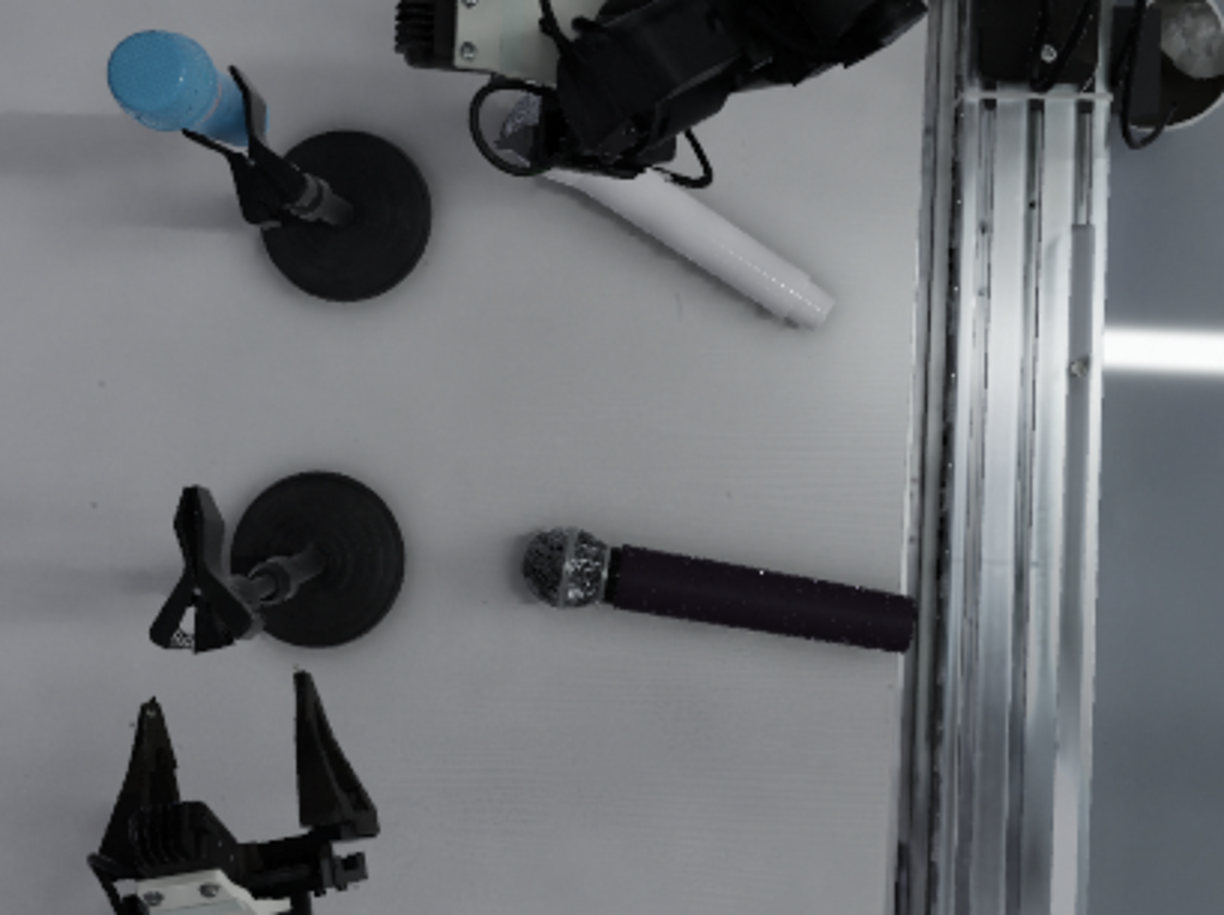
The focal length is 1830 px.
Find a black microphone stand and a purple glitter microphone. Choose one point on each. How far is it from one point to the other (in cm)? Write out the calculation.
Black microphone stand: pixel (342, 183), depth: about 116.4 cm
Purple glitter microphone: pixel (734, 596), depth: about 111.1 cm
Gap in the image plane: about 35.1 cm
Depth gap = 116.4 - 111.1 = 5.3 cm
Total distance = sqrt(gap in the image plane^2 + depth gap^2) = sqrt(35.1^2 + 5.3^2) = 35.5 cm
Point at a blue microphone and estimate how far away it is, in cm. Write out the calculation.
Location: (199, 103)
Opposite edges: (172, 131), (190, 39)
Span in pixels = sqrt((190 - 172)^2 + (131 - 39)^2) = 94 px
True span: about 4.5 cm
Distance from the camera = focal length * true span / span in pixels = 1830 * 4.5 / 94 = 87.6 cm
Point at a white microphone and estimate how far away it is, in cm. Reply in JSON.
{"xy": [698, 237], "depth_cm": 113.1}
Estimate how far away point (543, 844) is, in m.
1.15
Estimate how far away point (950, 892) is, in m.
1.12
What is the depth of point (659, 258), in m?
1.17
